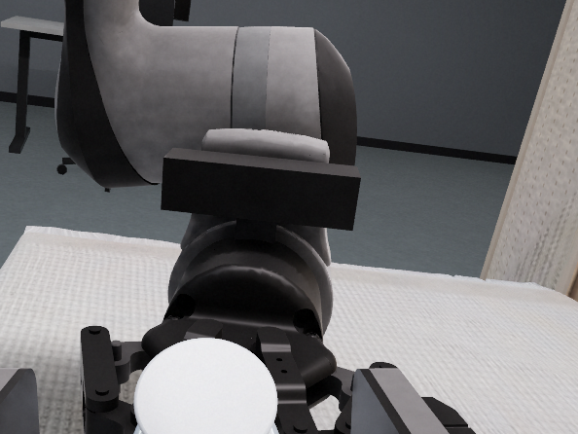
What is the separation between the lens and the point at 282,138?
33.4cm

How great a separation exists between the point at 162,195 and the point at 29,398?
210 millimetres

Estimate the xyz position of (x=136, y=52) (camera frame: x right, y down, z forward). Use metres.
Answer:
(-0.086, -0.093, 0.380)

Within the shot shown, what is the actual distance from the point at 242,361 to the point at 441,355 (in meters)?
0.565

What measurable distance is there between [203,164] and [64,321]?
0.342 metres

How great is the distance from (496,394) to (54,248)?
0.488 metres

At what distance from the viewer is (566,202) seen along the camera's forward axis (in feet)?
3.502

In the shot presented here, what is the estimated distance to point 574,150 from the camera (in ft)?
3.590

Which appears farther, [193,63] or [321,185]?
[193,63]

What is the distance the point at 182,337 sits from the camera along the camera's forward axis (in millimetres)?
282

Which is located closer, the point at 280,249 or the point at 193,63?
the point at 280,249

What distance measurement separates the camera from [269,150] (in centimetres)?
33.3

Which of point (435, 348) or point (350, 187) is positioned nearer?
point (350, 187)

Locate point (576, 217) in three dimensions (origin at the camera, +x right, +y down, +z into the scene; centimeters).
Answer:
(40.4, 0.3, 100.9)

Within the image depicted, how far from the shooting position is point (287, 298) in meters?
0.300

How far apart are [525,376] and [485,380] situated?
5.3 centimetres

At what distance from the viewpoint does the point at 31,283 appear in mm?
646

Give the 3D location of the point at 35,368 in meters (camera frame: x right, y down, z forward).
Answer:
(-0.197, 0.117, 0.500)

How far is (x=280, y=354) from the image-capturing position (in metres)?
0.265

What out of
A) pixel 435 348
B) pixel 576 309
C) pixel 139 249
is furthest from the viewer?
pixel 576 309

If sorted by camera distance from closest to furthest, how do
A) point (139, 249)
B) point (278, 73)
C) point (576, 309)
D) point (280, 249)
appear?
point (280, 249), point (278, 73), point (139, 249), point (576, 309)

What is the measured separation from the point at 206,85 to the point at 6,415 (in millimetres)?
299

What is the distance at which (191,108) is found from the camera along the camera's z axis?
14.81 inches
